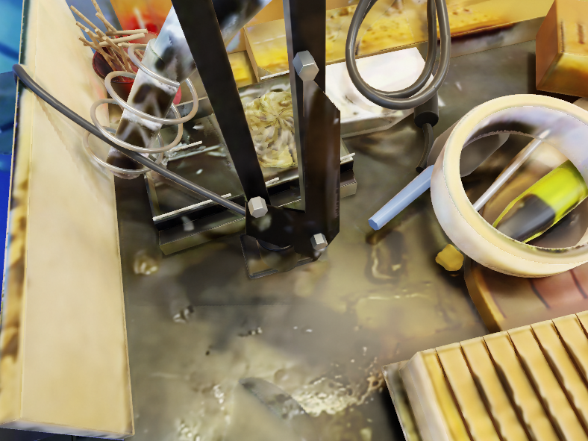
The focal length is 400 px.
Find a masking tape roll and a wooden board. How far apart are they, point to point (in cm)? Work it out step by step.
Masking tape roll: pixel (582, 139), depth ≈ 21.2 cm
Wooden board: pixel (69, 207), depth ≈ 18.4 cm
Offset across the image ≈ 25.6 cm
Depth offset = 21.2 - 18.4 = 2.8 cm
Distance = sqrt(offset across the image^2 + depth offset^2) = sqrt(25.6^2 + 2.8^2) = 25.8 cm
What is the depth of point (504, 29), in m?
0.30
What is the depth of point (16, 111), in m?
0.17
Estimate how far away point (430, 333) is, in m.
0.21
